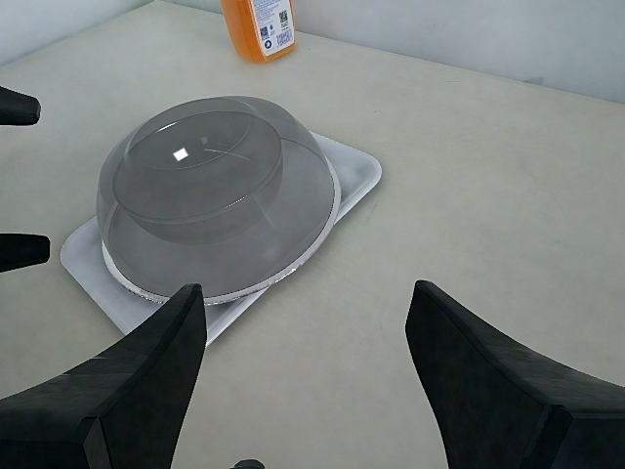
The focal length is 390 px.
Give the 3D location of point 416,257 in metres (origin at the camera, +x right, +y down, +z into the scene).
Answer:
(0.082, 0.018, 0.307)

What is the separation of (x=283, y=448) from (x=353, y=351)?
7.3 cm

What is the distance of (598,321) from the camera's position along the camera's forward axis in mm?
254

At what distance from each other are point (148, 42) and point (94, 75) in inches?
4.93

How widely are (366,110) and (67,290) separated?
0.35m

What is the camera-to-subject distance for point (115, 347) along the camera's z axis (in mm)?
87

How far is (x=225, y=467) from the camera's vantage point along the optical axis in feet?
0.74

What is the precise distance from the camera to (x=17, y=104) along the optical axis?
0.21 m

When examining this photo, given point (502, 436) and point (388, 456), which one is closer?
point (502, 436)

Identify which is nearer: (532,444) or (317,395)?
(532,444)

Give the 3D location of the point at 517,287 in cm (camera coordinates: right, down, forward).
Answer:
(14.6, 3.8, 27.8)

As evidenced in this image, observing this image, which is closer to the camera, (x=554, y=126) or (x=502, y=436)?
(x=502, y=436)

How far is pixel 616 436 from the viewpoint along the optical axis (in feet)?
0.20

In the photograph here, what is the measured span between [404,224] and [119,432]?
29.2 centimetres

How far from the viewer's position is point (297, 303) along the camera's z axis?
293 millimetres

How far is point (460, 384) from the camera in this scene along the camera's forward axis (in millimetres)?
94

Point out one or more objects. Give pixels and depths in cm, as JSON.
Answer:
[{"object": "large transparent grey bowl", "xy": [228, 226], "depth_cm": 26.4}]

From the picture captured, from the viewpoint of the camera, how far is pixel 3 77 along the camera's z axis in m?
0.68
